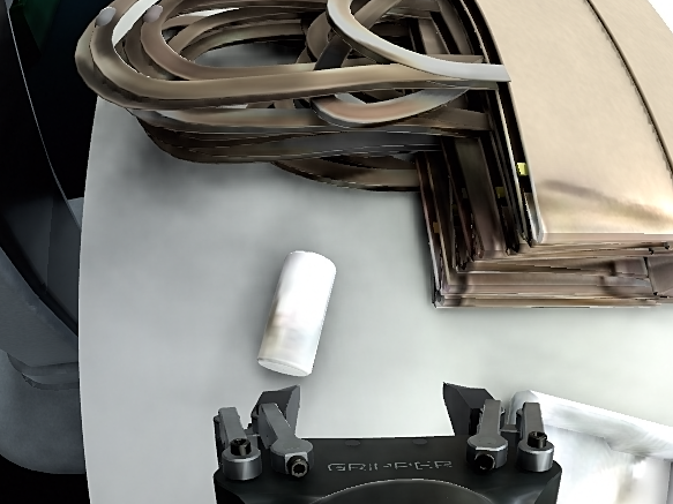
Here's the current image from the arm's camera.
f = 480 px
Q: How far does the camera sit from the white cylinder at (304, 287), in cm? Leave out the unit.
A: 30.2
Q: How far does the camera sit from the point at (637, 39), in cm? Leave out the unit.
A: 36.2
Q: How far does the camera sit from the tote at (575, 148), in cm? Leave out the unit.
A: 28.8
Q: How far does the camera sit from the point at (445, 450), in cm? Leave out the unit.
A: 12.5
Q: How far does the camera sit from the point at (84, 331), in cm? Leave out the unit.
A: 30.8
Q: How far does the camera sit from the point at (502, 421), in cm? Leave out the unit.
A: 15.4
